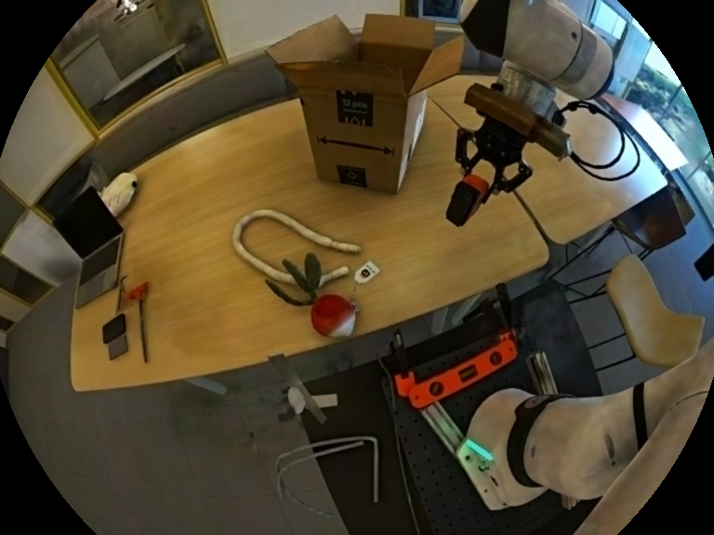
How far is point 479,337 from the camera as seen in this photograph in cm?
42.2

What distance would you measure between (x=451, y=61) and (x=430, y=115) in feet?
1.490

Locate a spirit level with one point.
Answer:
[507,349]

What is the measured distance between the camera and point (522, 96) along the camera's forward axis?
0.232m

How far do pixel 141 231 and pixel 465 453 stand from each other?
0.991 metres

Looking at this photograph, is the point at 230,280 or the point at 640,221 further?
the point at 640,221

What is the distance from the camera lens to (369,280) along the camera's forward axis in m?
0.508

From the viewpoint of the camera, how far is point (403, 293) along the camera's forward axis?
0.495 m

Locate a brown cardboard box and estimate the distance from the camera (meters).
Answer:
(371,129), 0.443 meters

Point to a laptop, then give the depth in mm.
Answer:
(84,237), 537 mm

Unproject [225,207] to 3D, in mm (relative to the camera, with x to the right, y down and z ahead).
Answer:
(-353, -161, 616)

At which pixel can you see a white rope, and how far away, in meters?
(264, 213), 0.579 meters

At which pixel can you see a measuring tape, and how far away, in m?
(475, 190), 0.360 m

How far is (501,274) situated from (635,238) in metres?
1.287

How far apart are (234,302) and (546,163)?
3.266ft

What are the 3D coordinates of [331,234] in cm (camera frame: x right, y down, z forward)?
(-5.6, -7.2, 55.9)

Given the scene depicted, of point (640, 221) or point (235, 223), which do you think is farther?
point (640, 221)

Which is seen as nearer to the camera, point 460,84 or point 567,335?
point 567,335

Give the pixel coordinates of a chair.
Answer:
[640,317]

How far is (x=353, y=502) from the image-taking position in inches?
12.15

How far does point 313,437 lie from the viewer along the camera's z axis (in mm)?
365

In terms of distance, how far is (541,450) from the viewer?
0.530ft

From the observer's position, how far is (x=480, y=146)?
344 millimetres
